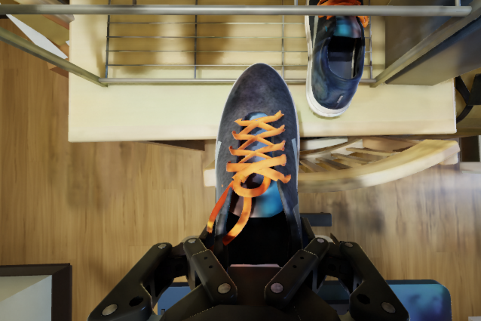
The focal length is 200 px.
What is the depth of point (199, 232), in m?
1.189
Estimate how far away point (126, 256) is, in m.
1.182
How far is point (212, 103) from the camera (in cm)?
45.2
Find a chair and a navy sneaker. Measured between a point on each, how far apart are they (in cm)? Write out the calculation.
Chair: pixel (378, 172), depth ≈ 34.6 cm
Navy sneaker: pixel (330, 37), depth ≈ 32.0 cm
Gap across the image ≈ 23.9 cm
Depth gap = 34.6 - 32.0 = 2.6 cm
Distance = sqrt(gap across the image^2 + depth gap^2) = sqrt(23.9^2 + 2.6^2) = 24.0 cm
